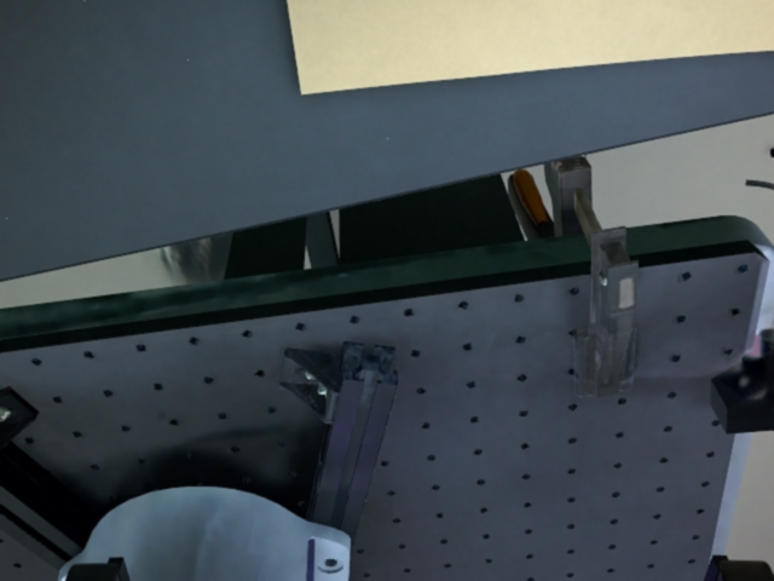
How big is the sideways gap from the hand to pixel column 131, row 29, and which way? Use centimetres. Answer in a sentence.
I need to move sideways to line up with pixel column 131, row 29, and the move is 11.5 centimetres left.

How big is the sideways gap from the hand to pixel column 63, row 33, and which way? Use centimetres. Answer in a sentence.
I need to move sideways to line up with pixel column 63, row 33, and the move is 14.4 centimetres left.

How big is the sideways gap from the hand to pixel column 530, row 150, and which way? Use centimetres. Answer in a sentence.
I need to move sideways to line up with pixel column 530, row 150, and the move is 6.5 centimetres right.

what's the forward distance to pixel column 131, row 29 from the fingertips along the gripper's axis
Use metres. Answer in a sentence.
In the gripper's forward direction, the gap from the tips to pixel column 131, row 29 measures 0.253 metres.

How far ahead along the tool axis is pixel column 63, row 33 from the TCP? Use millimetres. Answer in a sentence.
Moving straight along its axis, the tool tip reaches the level of pixel column 63, row 33 after 251 millimetres.

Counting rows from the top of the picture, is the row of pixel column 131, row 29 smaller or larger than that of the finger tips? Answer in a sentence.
The row number is smaller for pixel column 131, row 29.

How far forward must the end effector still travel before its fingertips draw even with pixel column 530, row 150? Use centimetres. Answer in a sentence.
Only counting the approach direction, pixel column 530, row 150 is forward of the fingertip plane by 26.5 centimetres.

